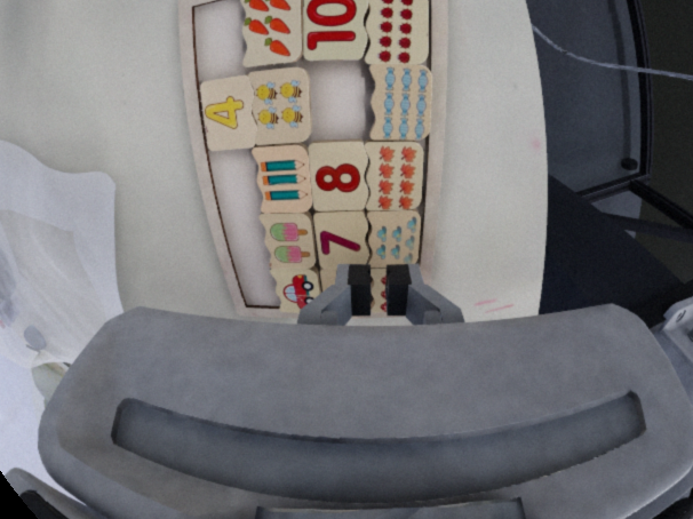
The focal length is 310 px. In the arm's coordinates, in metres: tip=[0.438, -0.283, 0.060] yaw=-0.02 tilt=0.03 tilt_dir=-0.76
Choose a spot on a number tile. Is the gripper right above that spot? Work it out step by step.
Number tile: at (333, 244)
Where the gripper would land: (375, 244)
Offset right in the image ≈ -0.023 m
Offset up in the image ≈ 0.000 m
Image right, in the arm's axes = (cos(yaw), sin(yaw)) = (cos(-0.02), sin(-0.02)) = (1.000, -0.020)
Image up, in the arm's axes = (-sin(yaw), cos(yaw)) = (0.020, 1.000)
Move = offset right × image right + offset up × image up = -0.023 × (1.000, -0.020) + 0.000 × (0.020, 1.000) = (-0.023, 0.000) m
New position = tip + move = (0.438, -0.283) + (-0.023, 0.000) = (0.415, -0.283) m
Distance to move = √((-0.023)² + 0.000²) = 0.023 m
Lined up (within 0.02 m)? 0.023 ≥ 0.02, so no
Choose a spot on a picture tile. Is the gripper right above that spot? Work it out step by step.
Picture tile: at (277, 119)
Where the gripper would land: (375, 244)
Offset right in the image ≈ -0.046 m
Offset up in the image ≈ 0.067 m
Image right, in the arm's axes = (cos(yaw), sin(yaw)) = (cos(-0.02), sin(-0.02)) = (1.000, -0.020)
Image up, in the arm's axes = (-sin(yaw), cos(yaw)) = (0.020, 1.000)
Move = offset right × image right + offset up × image up = -0.046 × (1.000, -0.020) + 0.067 × (0.020, 1.000) = (-0.045, 0.068) m
New position = tip + move = (0.438, -0.283) + (-0.045, 0.068) = (0.393, -0.215) m
Distance to move = √((-0.045)² + 0.068²) = 0.082 m
Lined up (within 0.02 m)? 0.082 ≥ 0.02, so no
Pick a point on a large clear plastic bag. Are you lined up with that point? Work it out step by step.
Large clear plastic bag: at (56, 229)
Where the gripper would land: (375, 244)
Offset right in the image ≈ -0.227 m
Offset up in the image ≈ 0.016 m
Image right, in the arm's axes = (cos(yaw), sin(yaw)) = (cos(-0.02), sin(-0.02)) = (1.000, -0.020)
Image up, in the arm's axes = (-sin(yaw), cos(yaw)) = (0.020, 1.000)
Move = offset right × image right + offset up × image up = -0.227 × (1.000, -0.020) + 0.016 × (0.020, 1.000) = (-0.227, 0.021) m
New position = tip + move = (0.438, -0.283) + (-0.227, 0.021) = (0.211, -0.262) m
Distance to move = √((-0.227)² + 0.021²) = 0.228 m
Lined up (within 0.02 m)? 0.228 ≥ 0.02, so no
